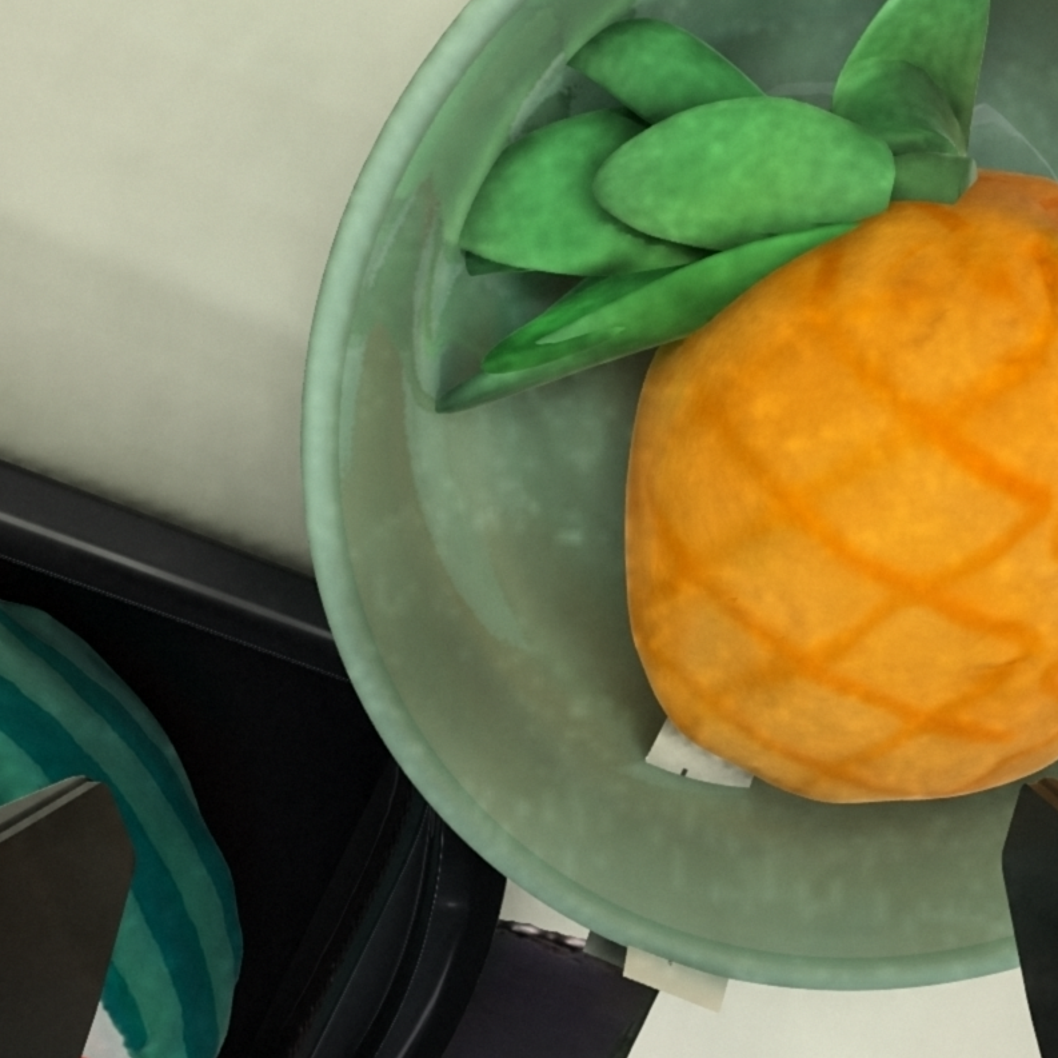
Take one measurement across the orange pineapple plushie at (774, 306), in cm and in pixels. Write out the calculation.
Real size ≈ 12.1 cm
Opposite edges: (622, 20), (1025, 776)
Apparent size = √((1025 - 622)² + (776 - 20)²) = 857 px
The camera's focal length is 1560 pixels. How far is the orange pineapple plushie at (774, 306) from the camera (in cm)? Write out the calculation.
Distance = focal length × real size / apparent size = 1560 × 12.1 / 857 = 22.0 cm
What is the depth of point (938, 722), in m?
0.219
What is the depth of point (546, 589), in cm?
25.7
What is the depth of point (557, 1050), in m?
0.337
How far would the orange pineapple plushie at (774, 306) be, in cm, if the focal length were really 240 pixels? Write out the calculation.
Distance = focal length × real size / apparent size = 240 × 12.1 / 857 = 3.4 cm
